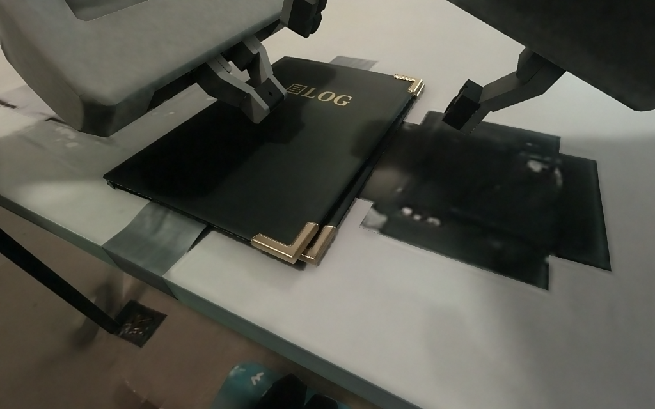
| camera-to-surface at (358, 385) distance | 5.9 in |
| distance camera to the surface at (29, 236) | 46.8 in |
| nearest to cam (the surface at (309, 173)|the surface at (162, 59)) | the surface at (162, 59) |
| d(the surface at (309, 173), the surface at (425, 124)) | 4.7 in |
